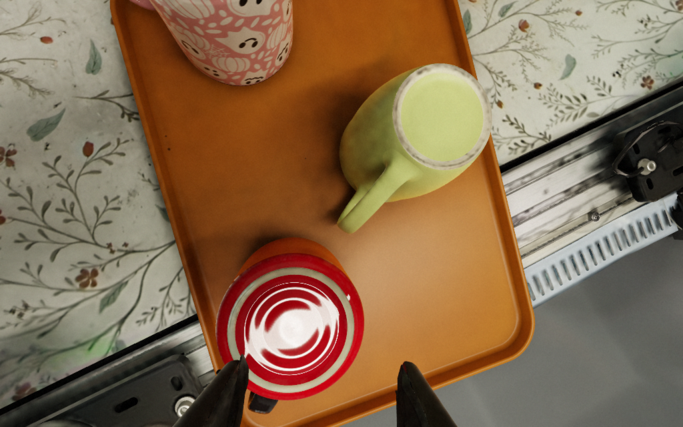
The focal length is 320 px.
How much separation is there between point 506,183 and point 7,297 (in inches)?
16.34

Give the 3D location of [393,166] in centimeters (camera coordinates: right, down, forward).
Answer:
(2.9, -2.6, 17.5)

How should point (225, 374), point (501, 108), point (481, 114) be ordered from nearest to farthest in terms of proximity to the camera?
point (225, 374), point (481, 114), point (501, 108)

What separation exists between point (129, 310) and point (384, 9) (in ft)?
1.06

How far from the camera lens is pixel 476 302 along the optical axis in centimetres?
28.6

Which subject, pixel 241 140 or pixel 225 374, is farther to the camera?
pixel 241 140

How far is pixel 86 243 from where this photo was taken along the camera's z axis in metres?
0.24

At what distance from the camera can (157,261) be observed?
24.8cm

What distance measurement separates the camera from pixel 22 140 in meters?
0.23

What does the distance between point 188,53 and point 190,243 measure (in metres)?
0.14

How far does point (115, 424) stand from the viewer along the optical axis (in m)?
0.22

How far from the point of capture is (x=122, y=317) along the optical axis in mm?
244

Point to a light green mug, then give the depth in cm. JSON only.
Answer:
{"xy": [415, 113], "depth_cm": 16.9}

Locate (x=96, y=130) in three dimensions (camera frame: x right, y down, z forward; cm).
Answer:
(-18.7, -6.3, 24.2)

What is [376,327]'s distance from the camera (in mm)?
272

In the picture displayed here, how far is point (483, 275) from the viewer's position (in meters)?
0.29

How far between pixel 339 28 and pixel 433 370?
0.31 metres

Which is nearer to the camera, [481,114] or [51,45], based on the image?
[481,114]

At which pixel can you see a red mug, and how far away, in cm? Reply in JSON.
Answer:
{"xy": [261, 313], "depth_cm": 17.4}
